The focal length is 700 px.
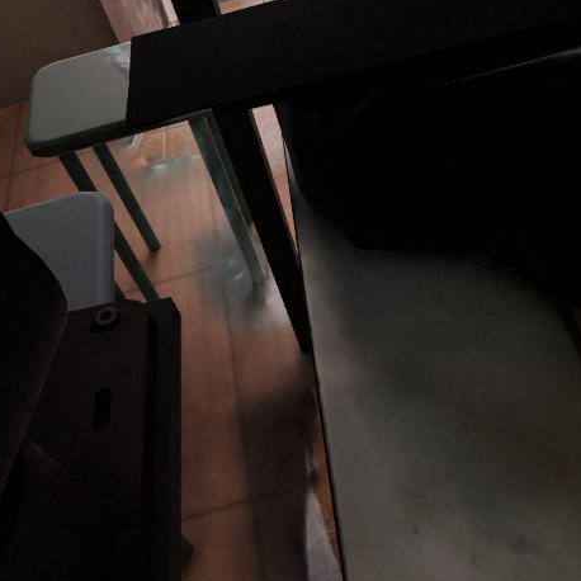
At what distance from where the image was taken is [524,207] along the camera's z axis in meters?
0.234

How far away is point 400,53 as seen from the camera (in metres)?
0.230

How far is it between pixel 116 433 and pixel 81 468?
1.5 centimetres

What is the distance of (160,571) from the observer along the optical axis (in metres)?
0.212

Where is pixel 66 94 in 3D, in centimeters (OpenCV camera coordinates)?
(-35.8, -31.5, 112.5)

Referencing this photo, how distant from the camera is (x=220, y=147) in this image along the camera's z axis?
1.342 meters

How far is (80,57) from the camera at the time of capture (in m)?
1.186

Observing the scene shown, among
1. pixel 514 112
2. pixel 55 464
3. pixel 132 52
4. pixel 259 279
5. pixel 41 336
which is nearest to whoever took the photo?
pixel 41 336

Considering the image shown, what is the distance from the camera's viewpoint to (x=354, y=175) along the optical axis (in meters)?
0.253

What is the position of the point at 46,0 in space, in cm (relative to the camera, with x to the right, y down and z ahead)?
(-63.2, -75.2, 180.9)

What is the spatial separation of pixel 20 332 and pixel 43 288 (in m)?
0.010

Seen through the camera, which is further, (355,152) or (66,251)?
(66,251)

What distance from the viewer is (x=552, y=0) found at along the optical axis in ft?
0.757

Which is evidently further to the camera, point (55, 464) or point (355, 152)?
point (355, 152)

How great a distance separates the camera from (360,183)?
0.255 metres

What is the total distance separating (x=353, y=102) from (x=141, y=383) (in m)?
0.120

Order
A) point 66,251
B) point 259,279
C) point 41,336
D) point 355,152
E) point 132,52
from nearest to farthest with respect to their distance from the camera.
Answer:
point 41,336 → point 355,152 → point 132,52 → point 66,251 → point 259,279

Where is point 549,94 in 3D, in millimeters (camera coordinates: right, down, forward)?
(80, -60, 210)

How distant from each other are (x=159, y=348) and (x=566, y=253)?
14.8 centimetres

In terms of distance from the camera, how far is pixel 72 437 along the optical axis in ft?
0.771

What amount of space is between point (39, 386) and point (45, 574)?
0.184ft

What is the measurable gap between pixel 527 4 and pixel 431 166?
0.063 metres
